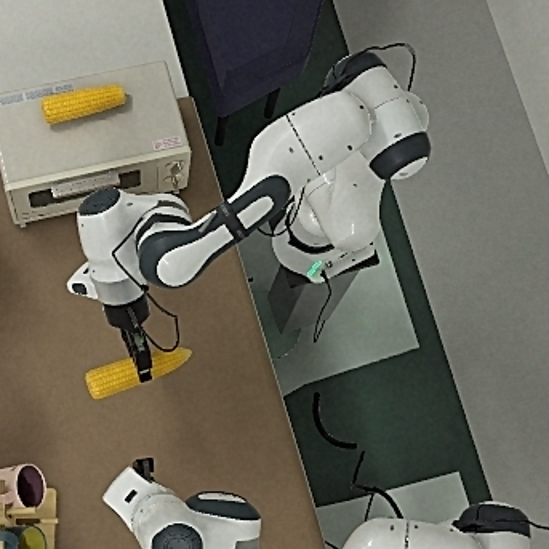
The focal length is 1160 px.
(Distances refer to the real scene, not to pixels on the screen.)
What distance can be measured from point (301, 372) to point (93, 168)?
1088 millimetres

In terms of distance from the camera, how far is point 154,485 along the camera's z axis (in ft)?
5.683

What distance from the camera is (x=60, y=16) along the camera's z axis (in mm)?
2499

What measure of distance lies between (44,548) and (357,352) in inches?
50.93

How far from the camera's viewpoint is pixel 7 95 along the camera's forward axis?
2213mm

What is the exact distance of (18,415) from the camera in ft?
7.332

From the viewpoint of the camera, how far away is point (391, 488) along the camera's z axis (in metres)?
3.034

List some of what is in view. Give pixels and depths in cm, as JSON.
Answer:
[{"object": "blue mug", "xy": [18, 541], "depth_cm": 195.5}]

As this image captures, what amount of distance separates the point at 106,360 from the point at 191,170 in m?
0.442

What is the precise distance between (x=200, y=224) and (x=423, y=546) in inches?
22.45

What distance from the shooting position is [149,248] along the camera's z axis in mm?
1750

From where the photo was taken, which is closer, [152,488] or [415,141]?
[152,488]

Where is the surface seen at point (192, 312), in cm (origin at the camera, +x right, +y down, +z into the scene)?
(-16.4, 7.7, 233.8)

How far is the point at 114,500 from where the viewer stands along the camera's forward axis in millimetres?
1725

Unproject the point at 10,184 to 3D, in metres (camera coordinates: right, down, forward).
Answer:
(-0.493, -0.167, 2.160)

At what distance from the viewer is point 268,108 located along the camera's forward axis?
3.242 meters
